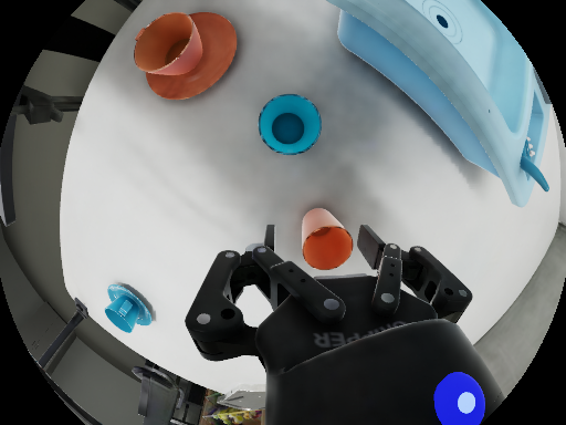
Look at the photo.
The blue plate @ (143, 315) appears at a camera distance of 25.7cm.
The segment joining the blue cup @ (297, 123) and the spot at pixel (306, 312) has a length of 14.8cm.
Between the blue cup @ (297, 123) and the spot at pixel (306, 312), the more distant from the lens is the blue cup @ (297, 123).
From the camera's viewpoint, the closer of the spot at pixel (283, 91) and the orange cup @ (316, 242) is the spot at pixel (283, 91).
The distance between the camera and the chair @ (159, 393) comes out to 88.1cm.
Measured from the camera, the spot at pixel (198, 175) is 18.2cm away.
